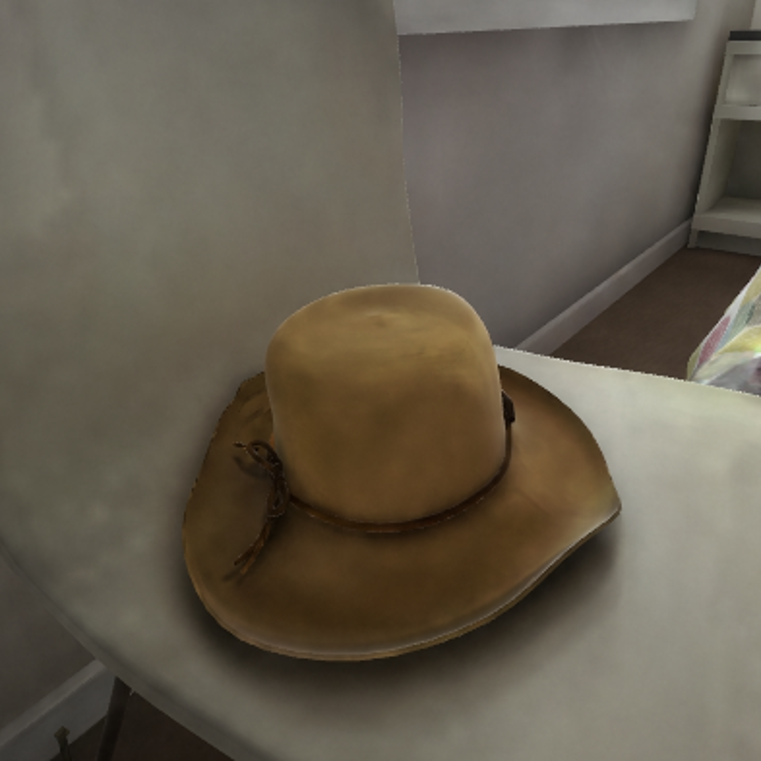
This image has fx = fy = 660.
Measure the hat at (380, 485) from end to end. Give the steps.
Real span ≈ 24.3 cm
Endpoints: (230, 631), (505, 365)
Span in the image = √((505 − 230)² + (631 − 365)²) = 383 px
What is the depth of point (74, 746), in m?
0.791
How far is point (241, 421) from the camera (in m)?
0.494
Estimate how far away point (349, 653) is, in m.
0.323
